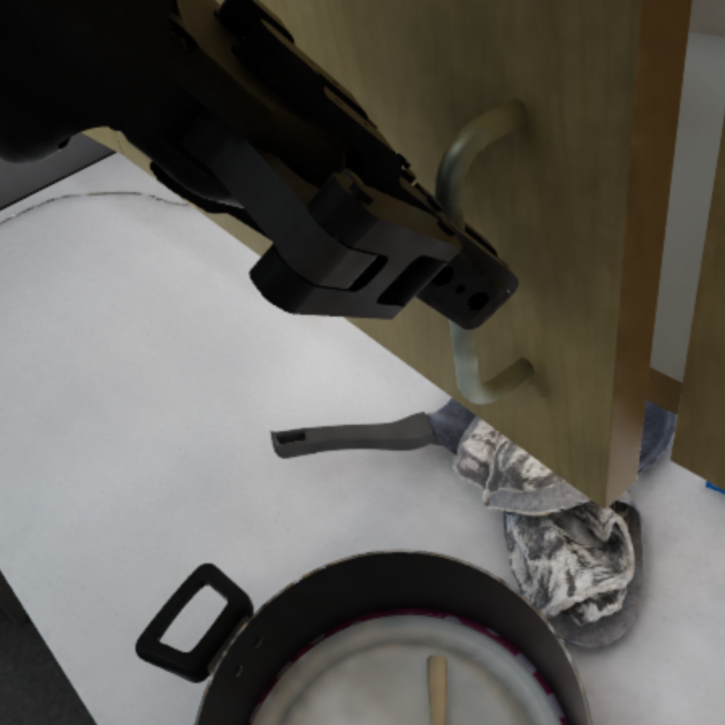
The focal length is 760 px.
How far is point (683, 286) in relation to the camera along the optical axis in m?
0.341

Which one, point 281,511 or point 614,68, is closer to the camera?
point 614,68

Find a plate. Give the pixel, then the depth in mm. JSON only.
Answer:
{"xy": [352, 709], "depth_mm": 544}

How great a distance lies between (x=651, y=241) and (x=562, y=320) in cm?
4.2

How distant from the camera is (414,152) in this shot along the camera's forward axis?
0.263 meters

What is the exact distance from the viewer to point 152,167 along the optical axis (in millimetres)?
165

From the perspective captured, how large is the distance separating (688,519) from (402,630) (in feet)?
0.857

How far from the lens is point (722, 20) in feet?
1.673

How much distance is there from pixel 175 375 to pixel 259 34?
769 mm

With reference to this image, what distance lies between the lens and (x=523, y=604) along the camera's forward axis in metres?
0.509

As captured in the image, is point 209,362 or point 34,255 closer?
point 209,362

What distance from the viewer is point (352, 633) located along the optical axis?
1.942 feet

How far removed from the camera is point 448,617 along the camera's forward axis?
0.589 meters

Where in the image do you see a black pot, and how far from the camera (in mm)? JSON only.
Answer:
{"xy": [417, 575], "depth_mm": 566}

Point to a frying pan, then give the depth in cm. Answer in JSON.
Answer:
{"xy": [431, 423], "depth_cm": 71.3}

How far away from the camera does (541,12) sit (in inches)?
7.30

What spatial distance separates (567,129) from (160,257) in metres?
0.950

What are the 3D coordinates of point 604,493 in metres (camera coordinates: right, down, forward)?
(0.089, 0.048, 0.281)

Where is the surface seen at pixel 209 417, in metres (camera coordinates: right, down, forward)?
(-0.166, 0.059, 0.832)

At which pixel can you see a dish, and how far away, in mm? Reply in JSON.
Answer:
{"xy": [428, 612], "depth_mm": 594}

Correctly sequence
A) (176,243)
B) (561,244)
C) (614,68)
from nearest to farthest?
(614,68)
(561,244)
(176,243)
